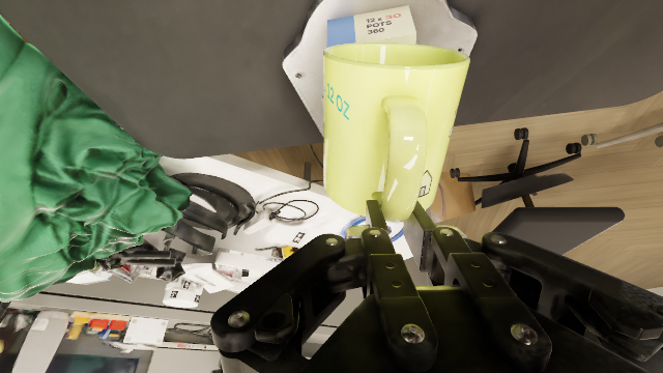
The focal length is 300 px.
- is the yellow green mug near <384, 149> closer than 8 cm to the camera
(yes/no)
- No
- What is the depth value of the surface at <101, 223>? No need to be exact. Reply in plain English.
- The camera sees the surface at <101, 223> at a depth of 48 cm.
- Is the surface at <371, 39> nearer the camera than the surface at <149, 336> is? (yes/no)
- Yes
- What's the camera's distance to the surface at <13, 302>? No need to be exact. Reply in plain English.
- The camera is separated from the surface at <13, 302> by 113 cm.
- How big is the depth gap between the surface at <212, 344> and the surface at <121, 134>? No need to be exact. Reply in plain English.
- From the viewpoint, the surface at <212, 344> is farther than the surface at <121, 134> by approximately 125 cm.
